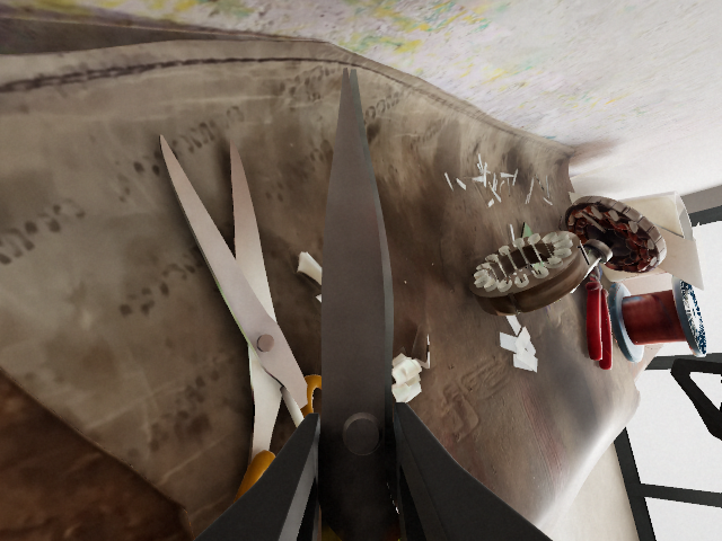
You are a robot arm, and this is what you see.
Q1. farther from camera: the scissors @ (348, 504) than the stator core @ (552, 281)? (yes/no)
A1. no

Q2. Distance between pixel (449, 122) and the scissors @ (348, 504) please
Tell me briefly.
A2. The distance from pixel (449, 122) to the scissors @ (348, 504) is 35.7 cm.

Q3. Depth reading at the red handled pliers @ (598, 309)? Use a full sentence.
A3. The distance between the lens and the red handled pliers @ (598, 309) is 55.8 cm.

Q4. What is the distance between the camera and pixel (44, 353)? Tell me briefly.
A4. The image puts pixel (44, 353) at a depth of 16.0 cm.

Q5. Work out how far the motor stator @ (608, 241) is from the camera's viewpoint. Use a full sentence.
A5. The distance between the lens and the motor stator @ (608, 241) is 52.5 cm.

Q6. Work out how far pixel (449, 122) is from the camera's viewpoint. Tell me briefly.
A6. The image puts pixel (449, 122) at a depth of 38.8 cm.

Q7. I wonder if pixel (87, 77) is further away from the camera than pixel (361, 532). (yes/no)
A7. yes

